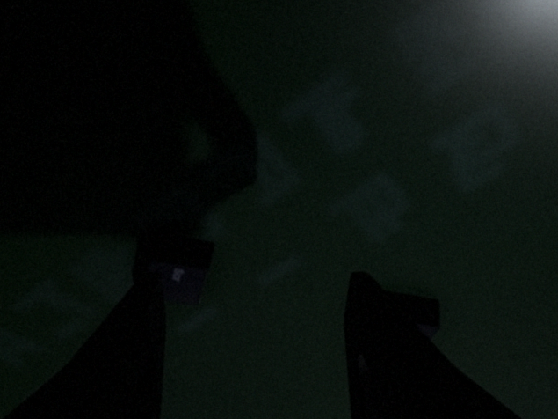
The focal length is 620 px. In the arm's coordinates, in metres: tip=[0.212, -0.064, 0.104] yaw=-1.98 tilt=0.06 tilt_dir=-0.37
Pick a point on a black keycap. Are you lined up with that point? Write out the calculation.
Black keycap: at (192, 256)
Where the gripper would land: (253, 187)
Error right in the picture ≈ -0.016 m
Error up in the picture ≈ -0.017 m
Picture right, in the arm's axes = (cos(yaw), sin(yaw)) = (cos(-1.98), sin(-1.98)) = (-0.398, -0.917)
Picture up, in the arm's axes = (-sin(yaw), cos(yaw)) = (0.917, -0.398)
Move = error right × picture right + error up × picture up = -0.016 × (-0.398, -0.917) + (-0.017) × (0.917, -0.398) = (-0.009, 0.021) m
New position = tip + move = (0.212, -0.064) + (-0.009, 0.021) = (0.203, -0.043) m
Distance to move = √((-0.009)² + 0.021²) = 0.023 m
Lined up (within 0.02 m)? 0.023 ≥ 0.02, so no
